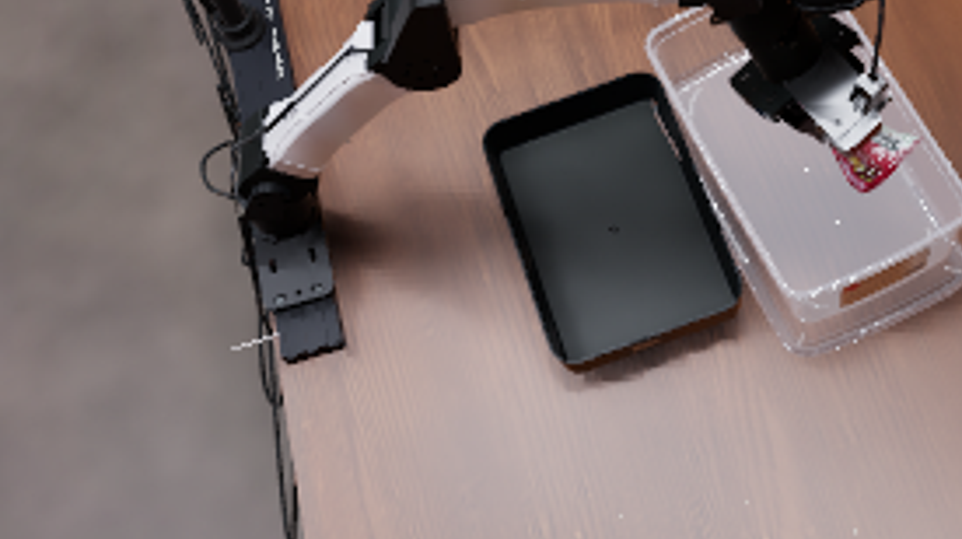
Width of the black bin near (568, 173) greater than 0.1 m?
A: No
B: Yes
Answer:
B
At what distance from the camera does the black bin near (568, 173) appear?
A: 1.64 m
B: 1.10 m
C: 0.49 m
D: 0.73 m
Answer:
A
